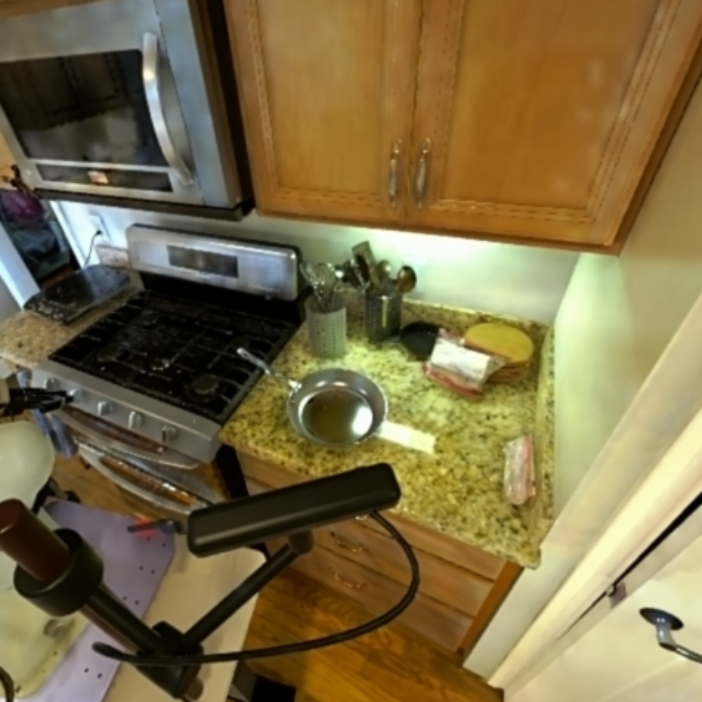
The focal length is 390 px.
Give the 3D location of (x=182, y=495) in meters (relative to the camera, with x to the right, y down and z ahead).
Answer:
(-0.588, 0.479, 1.287)

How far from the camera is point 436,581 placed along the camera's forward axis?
111.2 centimetres

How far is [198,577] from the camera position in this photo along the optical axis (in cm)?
71.9

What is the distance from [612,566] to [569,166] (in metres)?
0.71

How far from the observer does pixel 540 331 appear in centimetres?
124.0

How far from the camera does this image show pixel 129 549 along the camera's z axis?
724 mm

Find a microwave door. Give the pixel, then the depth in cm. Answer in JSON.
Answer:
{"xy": [95, 113], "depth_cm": 79.7}

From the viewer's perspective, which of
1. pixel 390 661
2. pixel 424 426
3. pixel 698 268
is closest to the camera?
pixel 698 268

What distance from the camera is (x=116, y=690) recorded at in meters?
0.59

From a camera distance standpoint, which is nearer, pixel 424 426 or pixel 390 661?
pixel 424 426

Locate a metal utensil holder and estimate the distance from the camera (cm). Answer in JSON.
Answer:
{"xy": [339, 315], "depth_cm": 116.4}

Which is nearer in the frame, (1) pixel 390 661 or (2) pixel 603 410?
(2) pixel 603 410

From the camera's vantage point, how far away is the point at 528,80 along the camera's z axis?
625 millimetres

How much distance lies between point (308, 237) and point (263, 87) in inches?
23.35

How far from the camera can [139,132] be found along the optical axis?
0.79 m

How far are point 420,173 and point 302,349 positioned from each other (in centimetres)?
71.6

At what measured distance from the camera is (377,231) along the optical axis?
1.22 meters

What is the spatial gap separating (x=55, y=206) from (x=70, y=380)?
104.5cm

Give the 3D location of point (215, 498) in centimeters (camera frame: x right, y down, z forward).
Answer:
(-44.3, 45.2, 120.5)
